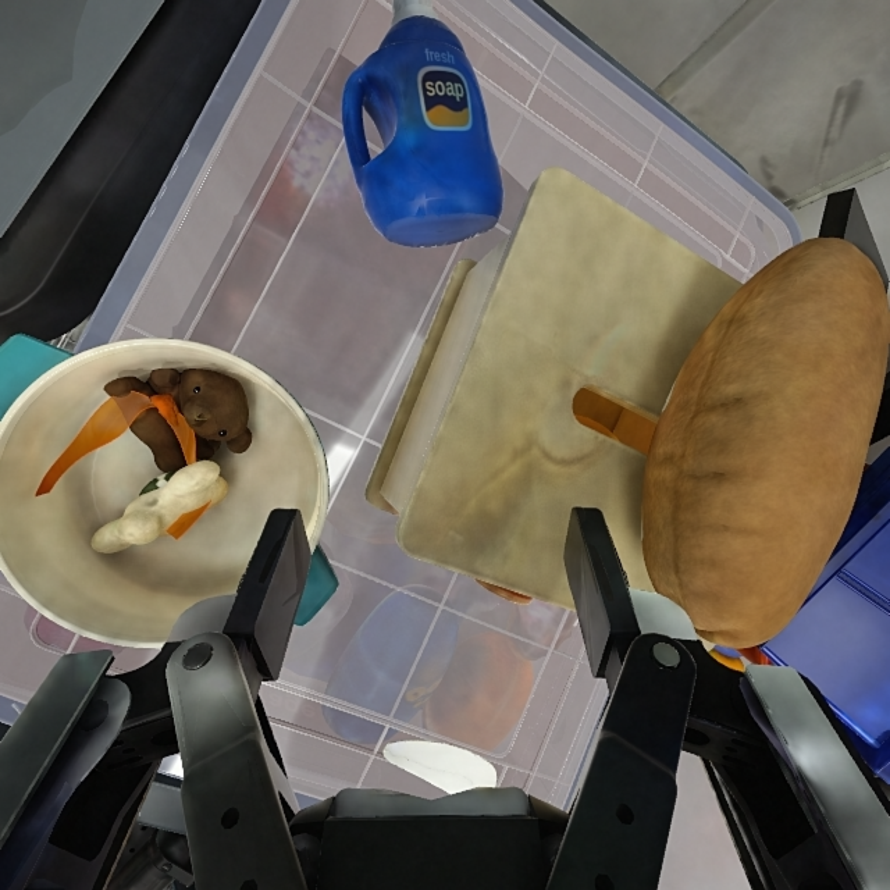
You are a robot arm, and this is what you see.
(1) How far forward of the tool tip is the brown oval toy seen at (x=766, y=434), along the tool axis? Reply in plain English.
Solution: The brown oval toy seen at (x=766, y=434): 0.4 inches.
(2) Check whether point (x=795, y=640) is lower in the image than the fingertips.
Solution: Yes.
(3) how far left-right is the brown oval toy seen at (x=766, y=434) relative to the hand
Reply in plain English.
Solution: It comes to 3.7 inches to the right.
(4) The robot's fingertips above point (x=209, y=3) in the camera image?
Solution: No.
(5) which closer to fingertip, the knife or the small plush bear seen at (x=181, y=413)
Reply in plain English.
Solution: Closest is the small plush bear.
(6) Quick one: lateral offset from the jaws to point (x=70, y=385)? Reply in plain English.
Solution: 5.9 inches to the left or so.
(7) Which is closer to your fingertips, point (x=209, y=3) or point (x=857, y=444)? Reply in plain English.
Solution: Should be point (x=857, y=444).
